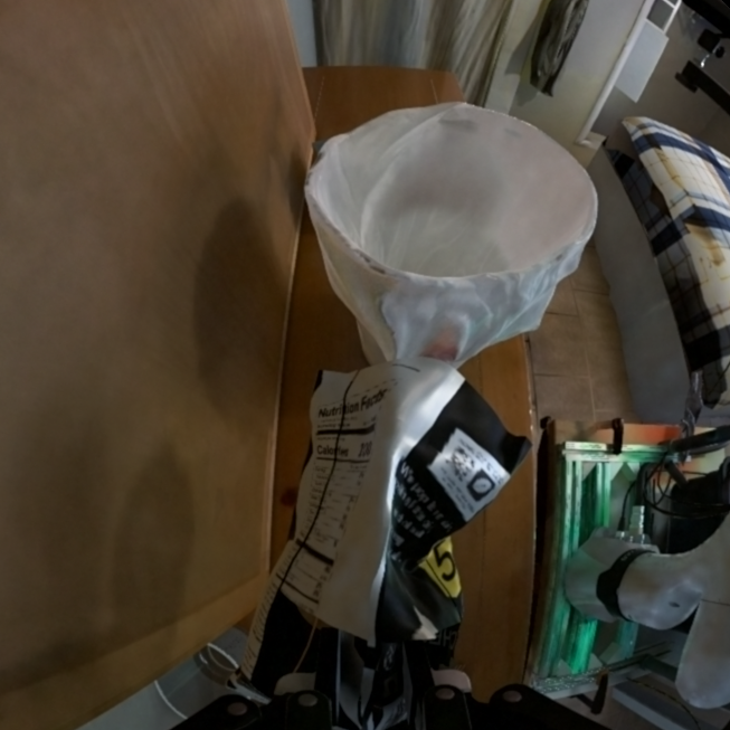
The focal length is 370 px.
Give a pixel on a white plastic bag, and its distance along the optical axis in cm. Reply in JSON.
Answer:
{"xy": [438, 237], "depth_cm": 43.2}

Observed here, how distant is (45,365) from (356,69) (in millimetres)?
1155

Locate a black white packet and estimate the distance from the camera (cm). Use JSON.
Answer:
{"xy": [395, 591], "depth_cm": 9.5}

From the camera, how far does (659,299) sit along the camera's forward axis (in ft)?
4.15

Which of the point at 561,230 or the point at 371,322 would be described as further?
the point at 561,230

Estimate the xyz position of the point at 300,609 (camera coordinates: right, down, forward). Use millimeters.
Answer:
(-30, 117, 148)

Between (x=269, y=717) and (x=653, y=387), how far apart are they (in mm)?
1815

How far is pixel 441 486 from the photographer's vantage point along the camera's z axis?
116 mm

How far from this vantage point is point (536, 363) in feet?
4.92

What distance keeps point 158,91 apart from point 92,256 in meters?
0.14

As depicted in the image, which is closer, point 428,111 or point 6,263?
point 6,263

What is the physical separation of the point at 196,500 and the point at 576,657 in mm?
724

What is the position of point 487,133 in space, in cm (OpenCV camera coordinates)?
(12.1, -22.8, 30.0)

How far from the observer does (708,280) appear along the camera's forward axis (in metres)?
0.95

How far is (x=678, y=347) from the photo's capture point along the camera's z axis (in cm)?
115.1

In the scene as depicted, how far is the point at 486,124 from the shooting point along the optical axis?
0.29 metres

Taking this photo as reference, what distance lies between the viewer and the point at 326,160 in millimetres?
261

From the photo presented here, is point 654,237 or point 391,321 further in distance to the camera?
point 654,237

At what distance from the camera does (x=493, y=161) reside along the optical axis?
322 mm
